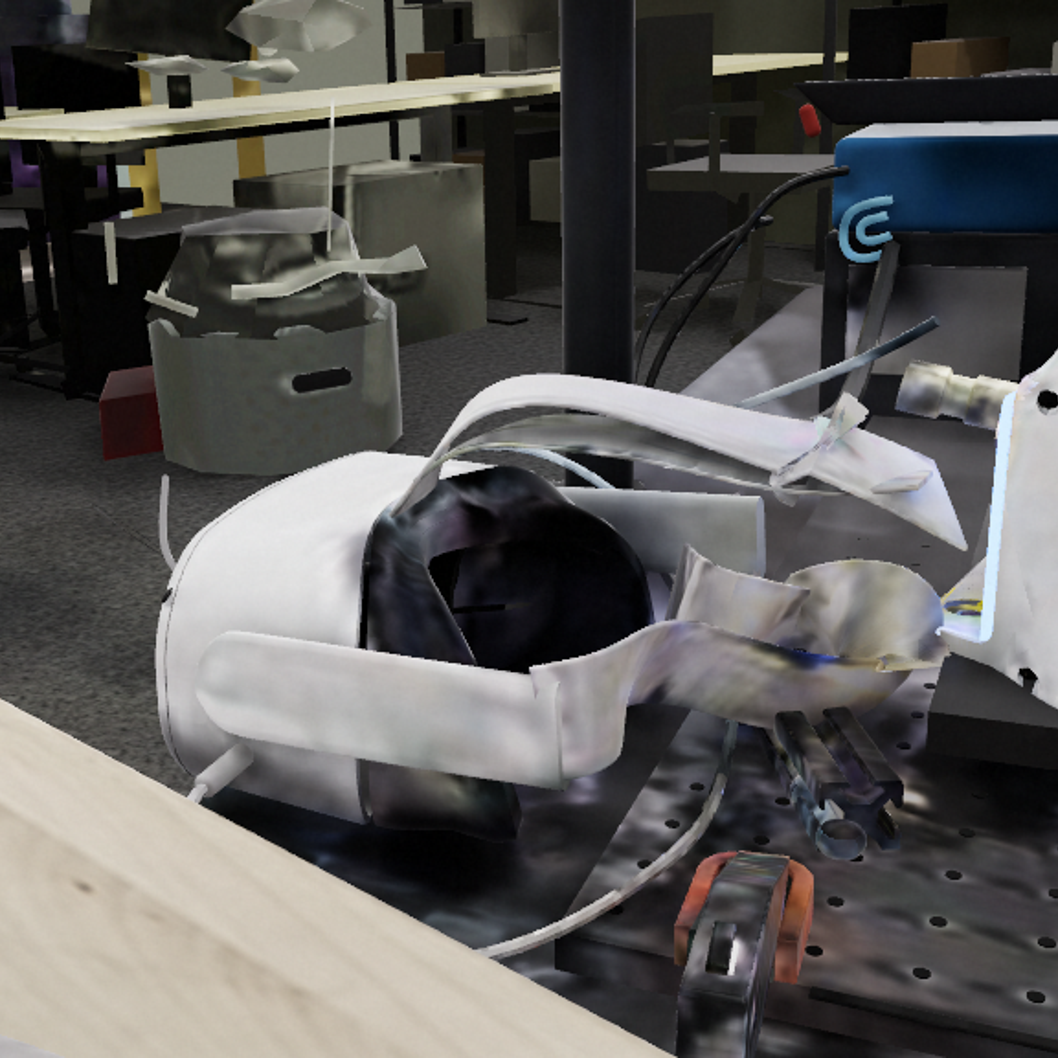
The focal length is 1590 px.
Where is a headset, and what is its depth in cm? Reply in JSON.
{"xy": [388, 704], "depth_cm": 43.0}
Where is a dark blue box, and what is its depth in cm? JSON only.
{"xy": [979, 180], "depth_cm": 82.5}
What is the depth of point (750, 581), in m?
0.498
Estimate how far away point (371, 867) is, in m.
0.467
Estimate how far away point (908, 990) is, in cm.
38.0
